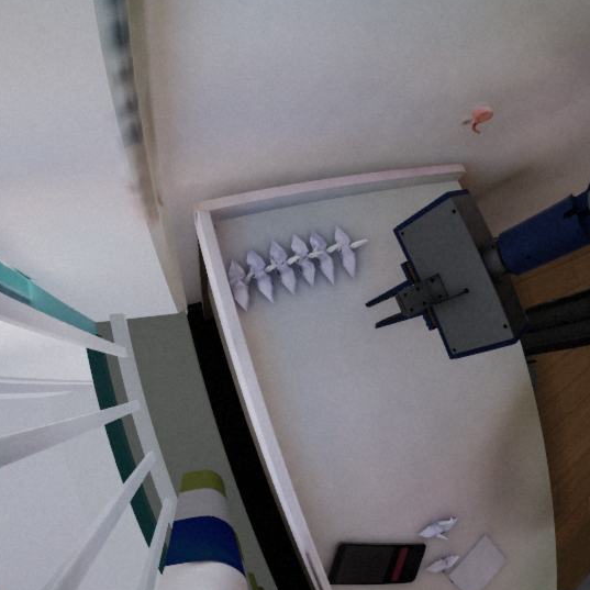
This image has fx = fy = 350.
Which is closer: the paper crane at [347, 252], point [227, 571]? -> Point [227, 571].
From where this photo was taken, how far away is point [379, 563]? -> Approx. 41.2 centimeters.
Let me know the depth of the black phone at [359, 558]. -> Approx. 40.8 centimeters.
